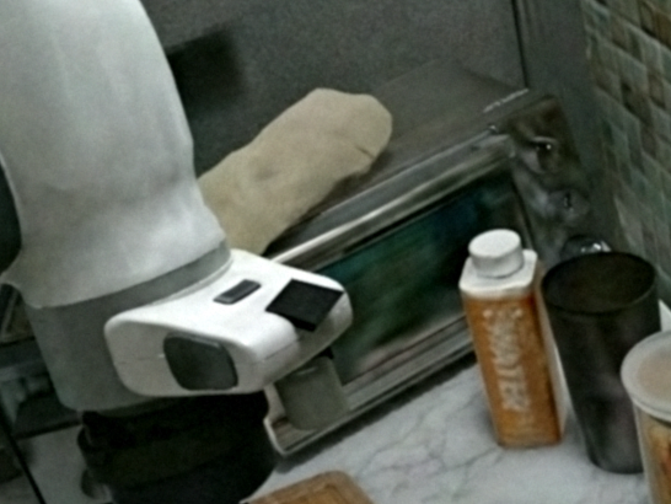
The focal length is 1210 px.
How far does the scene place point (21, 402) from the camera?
1.055 m

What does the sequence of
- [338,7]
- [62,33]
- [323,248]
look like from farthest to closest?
[338,7] → [323,248] → [62,33]

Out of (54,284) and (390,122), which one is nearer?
(54,284)

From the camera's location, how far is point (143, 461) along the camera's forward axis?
0.480m

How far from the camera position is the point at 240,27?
4.381 feet

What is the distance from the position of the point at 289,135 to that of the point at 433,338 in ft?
0.777

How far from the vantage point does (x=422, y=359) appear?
3.747 feet

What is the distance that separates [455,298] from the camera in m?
1.147

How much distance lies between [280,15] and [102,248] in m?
0.916

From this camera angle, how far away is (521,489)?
1.023m

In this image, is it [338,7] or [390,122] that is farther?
[338,7]

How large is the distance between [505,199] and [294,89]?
346 mm

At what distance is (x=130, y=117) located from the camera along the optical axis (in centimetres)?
45.7

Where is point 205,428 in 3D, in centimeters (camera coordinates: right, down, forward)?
(-5.2, 7.1, 48.2)

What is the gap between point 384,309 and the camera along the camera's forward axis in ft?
3.643

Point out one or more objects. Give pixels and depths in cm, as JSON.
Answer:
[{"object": "orange bottle", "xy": [520, 387], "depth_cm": 103.2}]

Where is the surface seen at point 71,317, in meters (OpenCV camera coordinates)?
(-0.103, 0.026, 0.466)

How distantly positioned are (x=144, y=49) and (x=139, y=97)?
21 mm
